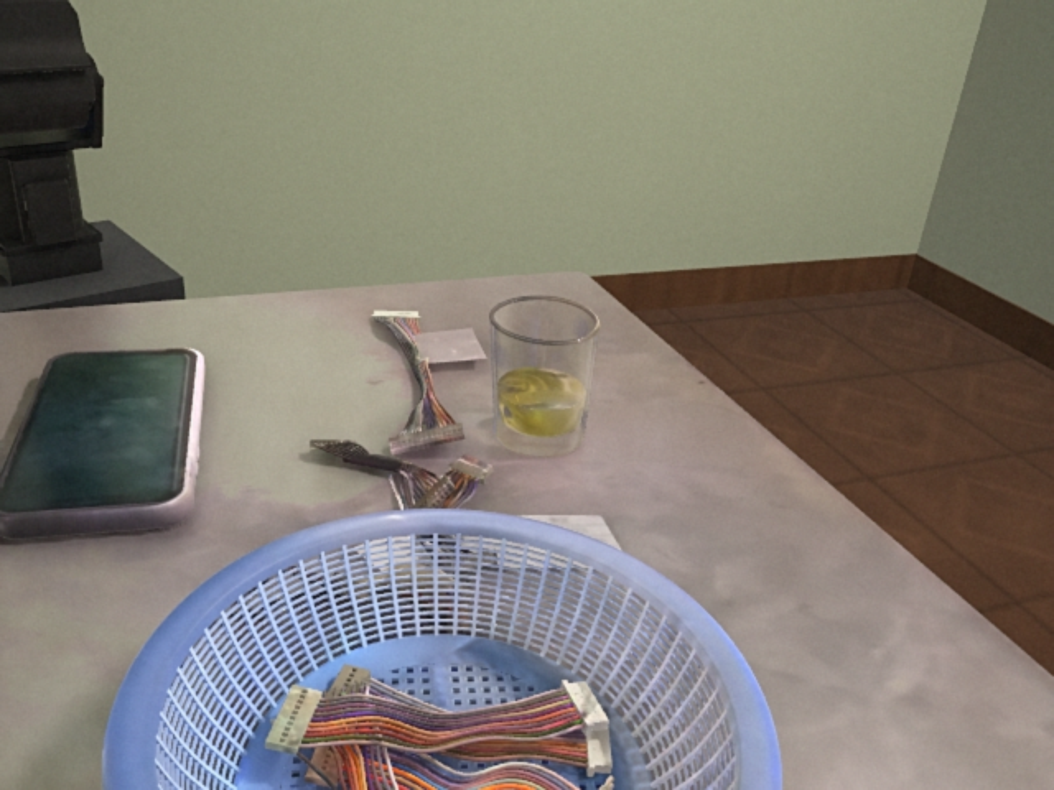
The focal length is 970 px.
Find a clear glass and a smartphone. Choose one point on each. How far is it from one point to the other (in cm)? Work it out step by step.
Clear glass: at (547, 349), depth ≈ 45.6 cm
Smartphone: at (116, 438), depth ≈ 45.5 cm
Difference in the image plane ≈ 20.7 cm
Depth difference = 45.6 − 45.5 = 0.1 cm
Distance = √(difference in the image plane² + depth difference²) = √(20.7² + 0.1²) = 20.7 cm
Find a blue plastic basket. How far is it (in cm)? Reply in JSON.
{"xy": [142, 757], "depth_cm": 25.7}
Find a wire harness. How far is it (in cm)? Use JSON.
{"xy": [346, 445], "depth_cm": 46.9}
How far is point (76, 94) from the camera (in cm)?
59.8
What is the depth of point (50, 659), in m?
0.347
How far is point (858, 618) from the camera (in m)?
0.399
